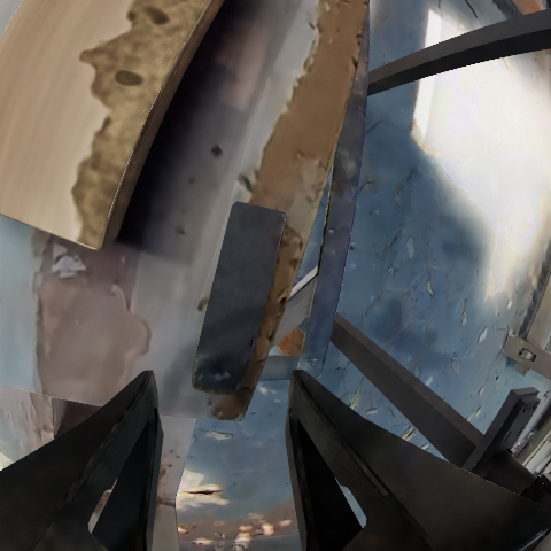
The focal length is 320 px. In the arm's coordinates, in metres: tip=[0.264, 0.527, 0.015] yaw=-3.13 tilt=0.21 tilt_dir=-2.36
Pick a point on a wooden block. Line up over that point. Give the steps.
Wooden block: at (116, 88)
Going straight down, the gripper lands at: (206, 336)
Offset right in the image ≈ -0.028 m
Offset up in the image ≈ 0.089 m
Image right, in the arm's axes = (cos(yaw), sin(yaw)) = (cos(-3.13), sin(-3.13)) = (-1.000, -0.012)
Image up, in the arm's axes = (-sin(yaw), cos(yaw)) = (0.012, -1.000)
Move = offset right · image right + offset up · image up = -0.028 · (-1.000, -0.012) + 0.089 · (0.012, -1.000) = (0.029, -0.089) m
New position = tip + move = (0.264, 0.527) + (0.029, -0.089) = (0.293, 0.438) m
Length of the move = √(0.029² + (-0.089)²) = 0.094 m
Lined up to begin with (within 0.02 m)? 0.094 ≥ 0.02, so no
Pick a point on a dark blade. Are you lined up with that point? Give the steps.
Dark blade: at (210, 375)
Going straight down, the gripper lands at: (206, 336)
Offset right in the image ≈ 0.002 m
Offset up in the image ≈ -0.019 m
Image right, in the arm's axes = (cos(yaw), sin(yaw)) = (cos(-3.13), sin(-3.13)) = (-1.000, -0.012)
Image up, in the arm's axes = (-sin(yaw), cos(yaw)) = (0.012, -1.000)
Move = offset right · image right + offset up · image up = 0.002 · (-1.000, -0.012) + (-0.019) · (0.012, -1.000) = (-0.002, 0.019) m
New position = tip + move = (0.264, 0.527) + (-0.002, 0.019) = (0.262, 0.546) m
Length of the move = √((-0.002)² + 0.019²) = 0.019 m
Lined up (within 0.02 m)? 0.019 < 0.02, so yes
